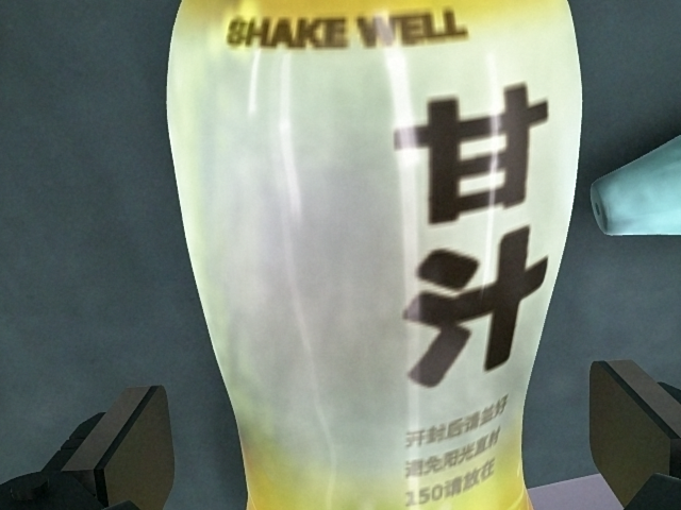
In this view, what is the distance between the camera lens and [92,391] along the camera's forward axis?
197mm

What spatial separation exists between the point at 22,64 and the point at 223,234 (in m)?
0.079

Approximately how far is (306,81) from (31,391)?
0.465ft

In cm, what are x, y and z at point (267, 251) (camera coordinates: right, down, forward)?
(-1.0, -0.1, 10.6)

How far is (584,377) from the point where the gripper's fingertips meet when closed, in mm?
73

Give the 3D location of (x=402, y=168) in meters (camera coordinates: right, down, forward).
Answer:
(0.008, -0.011, 0.097)

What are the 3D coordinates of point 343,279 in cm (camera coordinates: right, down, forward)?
(0.0, 0.4, 10.4)

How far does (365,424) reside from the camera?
0.118 m

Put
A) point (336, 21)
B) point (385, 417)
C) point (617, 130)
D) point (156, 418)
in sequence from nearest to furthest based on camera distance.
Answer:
point (336, 21) < point (385, 417) < point (156, 418) < point (617, 130)

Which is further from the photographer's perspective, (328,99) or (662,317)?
(662,317)

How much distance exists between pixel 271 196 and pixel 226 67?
0.060 feet

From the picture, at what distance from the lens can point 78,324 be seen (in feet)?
0.617

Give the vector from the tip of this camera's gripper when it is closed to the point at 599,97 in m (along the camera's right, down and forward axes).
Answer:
(0.050, -0.067, 0.010)

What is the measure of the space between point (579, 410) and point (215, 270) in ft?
0.422

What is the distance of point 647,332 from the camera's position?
19.2cm

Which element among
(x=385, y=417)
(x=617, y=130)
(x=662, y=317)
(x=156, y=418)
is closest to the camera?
(x=385, y=417)

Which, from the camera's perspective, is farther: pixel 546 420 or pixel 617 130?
pixel 546 420

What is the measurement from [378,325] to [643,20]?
9.7cm

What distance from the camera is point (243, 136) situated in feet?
0.329

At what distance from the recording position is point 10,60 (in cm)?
15.8

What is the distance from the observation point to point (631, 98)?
0.164 m

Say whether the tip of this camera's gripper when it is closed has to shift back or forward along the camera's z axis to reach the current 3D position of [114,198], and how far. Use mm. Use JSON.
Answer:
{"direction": "forward", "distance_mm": 19}

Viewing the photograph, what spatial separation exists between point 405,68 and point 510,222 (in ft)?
0.091

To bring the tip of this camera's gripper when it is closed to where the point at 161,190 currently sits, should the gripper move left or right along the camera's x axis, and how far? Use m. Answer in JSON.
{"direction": "left", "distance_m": 0.049}

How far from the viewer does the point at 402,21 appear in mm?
93

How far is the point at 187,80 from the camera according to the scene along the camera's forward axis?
0.107 metres

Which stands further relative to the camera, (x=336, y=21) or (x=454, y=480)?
(x=454, y=480)
